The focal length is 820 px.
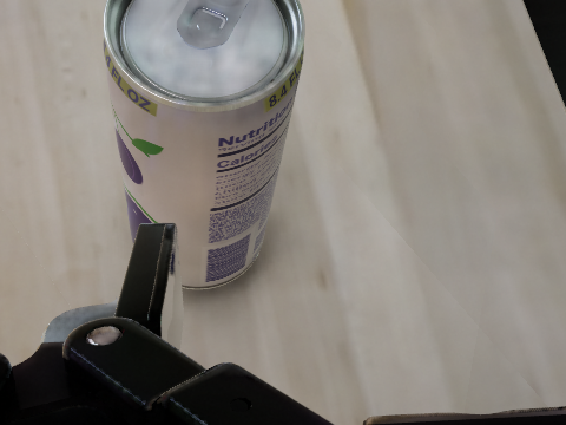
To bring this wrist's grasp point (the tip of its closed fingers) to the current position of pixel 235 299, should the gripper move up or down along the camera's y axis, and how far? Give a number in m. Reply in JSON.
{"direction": "down", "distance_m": 0.030}

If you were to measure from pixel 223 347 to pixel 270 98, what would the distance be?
0.133m

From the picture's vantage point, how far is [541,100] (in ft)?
1.229

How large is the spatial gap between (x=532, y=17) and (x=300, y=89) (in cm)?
109.2

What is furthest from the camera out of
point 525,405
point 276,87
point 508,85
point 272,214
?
point 508,85

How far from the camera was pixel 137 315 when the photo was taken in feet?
0.413

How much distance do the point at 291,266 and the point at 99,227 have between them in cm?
7.8

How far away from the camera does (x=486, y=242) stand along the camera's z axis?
0.342 meters

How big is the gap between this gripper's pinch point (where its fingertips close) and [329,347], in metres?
0.149

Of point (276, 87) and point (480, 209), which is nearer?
point (276, 87)

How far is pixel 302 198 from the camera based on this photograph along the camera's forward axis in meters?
0.341

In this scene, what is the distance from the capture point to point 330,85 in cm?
36.6

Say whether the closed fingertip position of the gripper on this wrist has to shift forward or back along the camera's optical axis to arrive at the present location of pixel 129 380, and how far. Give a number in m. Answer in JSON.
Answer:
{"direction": "back", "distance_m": 0.070}

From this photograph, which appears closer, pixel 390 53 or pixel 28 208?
pixel 28 208

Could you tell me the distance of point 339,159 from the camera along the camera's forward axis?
0.351 meters

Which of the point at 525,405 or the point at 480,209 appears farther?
the point at 480,209

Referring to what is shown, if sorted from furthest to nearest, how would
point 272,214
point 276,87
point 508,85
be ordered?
point 508,85 > point 272,214 > point 276,87

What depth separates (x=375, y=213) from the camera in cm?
34.2

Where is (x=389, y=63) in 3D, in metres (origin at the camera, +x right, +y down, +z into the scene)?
(0.049, -0.068, 0.375)

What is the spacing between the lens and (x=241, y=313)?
0.318 m

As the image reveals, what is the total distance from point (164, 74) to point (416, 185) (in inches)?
6.71

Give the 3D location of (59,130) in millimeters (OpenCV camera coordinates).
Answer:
(-94, -34, 343)

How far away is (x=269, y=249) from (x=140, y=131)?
124 millimetres

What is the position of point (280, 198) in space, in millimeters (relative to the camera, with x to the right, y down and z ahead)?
(-1, -6, 340)

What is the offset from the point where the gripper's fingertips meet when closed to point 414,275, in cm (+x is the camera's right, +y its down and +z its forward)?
(3.1, 2.2, 15.7)

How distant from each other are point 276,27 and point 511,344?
17.4 centimetres

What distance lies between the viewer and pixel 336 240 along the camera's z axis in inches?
13.19
